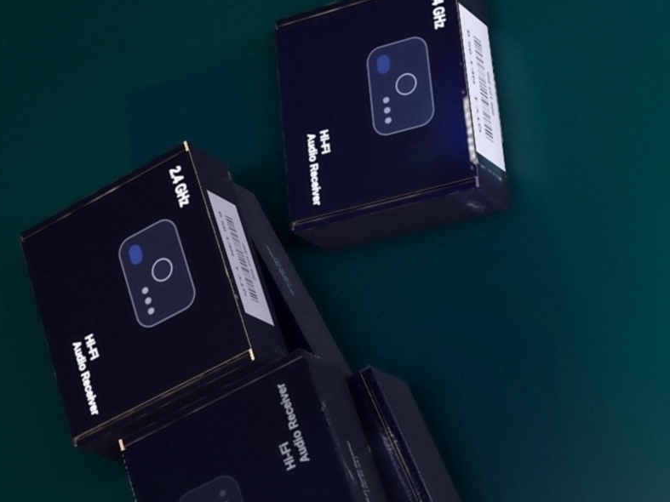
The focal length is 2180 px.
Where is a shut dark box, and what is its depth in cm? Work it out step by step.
Pixel: (357, 90)
Endpoints: (281, 123), (497, 96)
Apparent size = sqrt((497 - 281)^2 + (123 - 96)^2) = 218 px
Physical size ≈ 9.9 cm
Depth = focal length * physical size / apparent size = 2180 * 9.9 / 218 = 99.0 cm
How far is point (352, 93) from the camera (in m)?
0.99
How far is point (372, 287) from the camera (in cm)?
99.8
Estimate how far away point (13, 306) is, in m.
1.10
